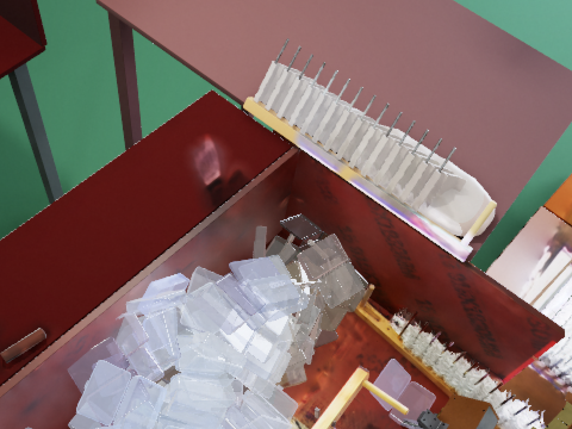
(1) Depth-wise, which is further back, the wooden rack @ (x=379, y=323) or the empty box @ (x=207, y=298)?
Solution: the wooden rack
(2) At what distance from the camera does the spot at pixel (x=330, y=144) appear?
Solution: 122 centimetres
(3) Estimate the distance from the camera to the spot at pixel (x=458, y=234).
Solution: 118 centimetres
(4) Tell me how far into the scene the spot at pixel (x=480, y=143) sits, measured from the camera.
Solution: 131 centimetres
